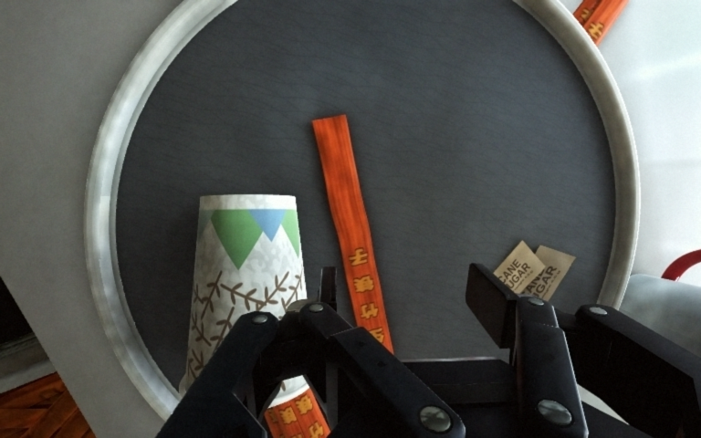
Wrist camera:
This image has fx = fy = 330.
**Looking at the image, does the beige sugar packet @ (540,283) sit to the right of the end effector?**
yep

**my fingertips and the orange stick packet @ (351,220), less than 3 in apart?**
nope

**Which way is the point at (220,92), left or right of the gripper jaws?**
Left, no doubt.

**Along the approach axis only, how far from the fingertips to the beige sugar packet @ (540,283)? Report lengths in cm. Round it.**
Looks like 12 cm.

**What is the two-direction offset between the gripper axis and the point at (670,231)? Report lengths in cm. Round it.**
The gripper should go 33 cm right and 4 cm down.

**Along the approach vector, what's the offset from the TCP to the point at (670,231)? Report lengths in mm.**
174 mm ahead.

